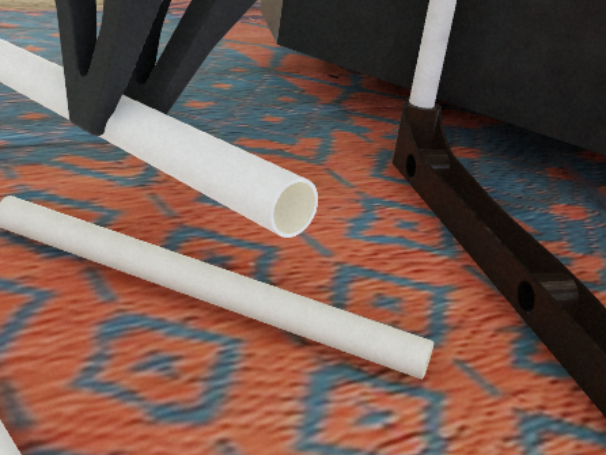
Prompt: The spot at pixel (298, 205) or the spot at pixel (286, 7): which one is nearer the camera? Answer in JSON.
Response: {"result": "spot at pixel (298, 205)"}

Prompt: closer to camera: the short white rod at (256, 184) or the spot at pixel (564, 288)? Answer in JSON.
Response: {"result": "short white rod at (256, 184)"}

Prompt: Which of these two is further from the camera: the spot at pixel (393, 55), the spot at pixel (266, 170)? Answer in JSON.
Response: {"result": "spot at pixel (393, 55)"}

